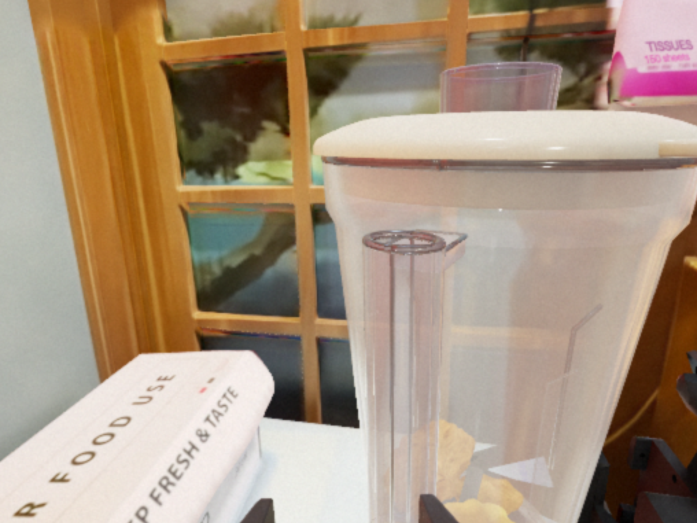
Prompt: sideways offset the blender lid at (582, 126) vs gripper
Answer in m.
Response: I'd say 0.060 metres to the right.

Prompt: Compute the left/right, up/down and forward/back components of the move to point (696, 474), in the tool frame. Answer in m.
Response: The TCP reaches point (696, 474) after a tool-frame translation of 0.164 metres to the right, 0.071 metres down and 0.095 metres forward.

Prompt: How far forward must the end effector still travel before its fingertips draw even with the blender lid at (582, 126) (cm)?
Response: I'd say 4.1 centimetres.

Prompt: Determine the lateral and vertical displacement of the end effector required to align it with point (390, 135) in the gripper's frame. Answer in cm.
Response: It's 1.3 centimetres to the right and 8.0 centimetres up in the gripper's frame.

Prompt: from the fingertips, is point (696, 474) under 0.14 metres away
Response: no

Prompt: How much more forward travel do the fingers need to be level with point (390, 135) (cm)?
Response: I'd say 5.6 centimetres.

